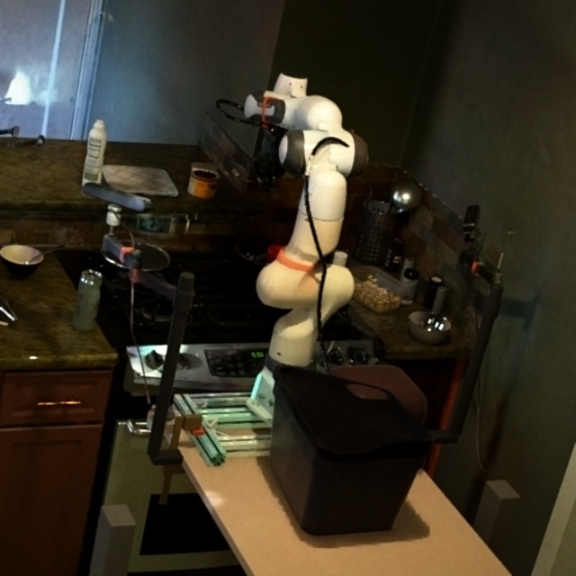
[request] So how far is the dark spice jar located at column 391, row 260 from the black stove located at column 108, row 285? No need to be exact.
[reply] 3 feet
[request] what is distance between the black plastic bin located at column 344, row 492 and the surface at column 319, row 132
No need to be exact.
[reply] 3 feet
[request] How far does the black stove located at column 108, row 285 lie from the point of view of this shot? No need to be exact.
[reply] 13 feet
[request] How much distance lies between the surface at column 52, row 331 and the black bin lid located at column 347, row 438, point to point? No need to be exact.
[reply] 3 feet
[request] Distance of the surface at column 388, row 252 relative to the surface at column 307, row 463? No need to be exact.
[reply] 5 feet
